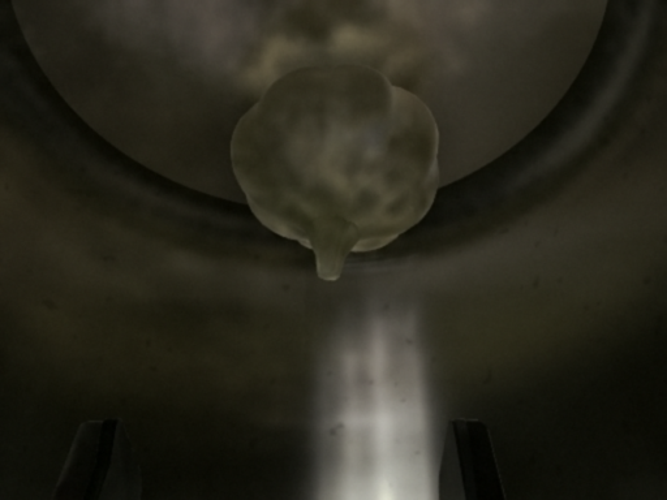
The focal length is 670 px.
### left or right to line up w/ the spot at pixel column 4, row 367?
I'm going with left.

### what's the side-to-side gap from the fingers to the spot at pixel column 143, row 47
Round it.
Roughly 3 centimeters left for the spot at pixel column 143, row 47.

### Say whether the spot at pixel column 215, row 151 is left of the gripper. Yes or no?
yes

### Approach-axis distance from fingertips to the spot at pixel column 215, row 151, please. Round it.
8 centimeters forward.

### how far ahead along the gripper direction is the spot at pixel column 143, row 47
Round it.
Around 7 centimeters forward.

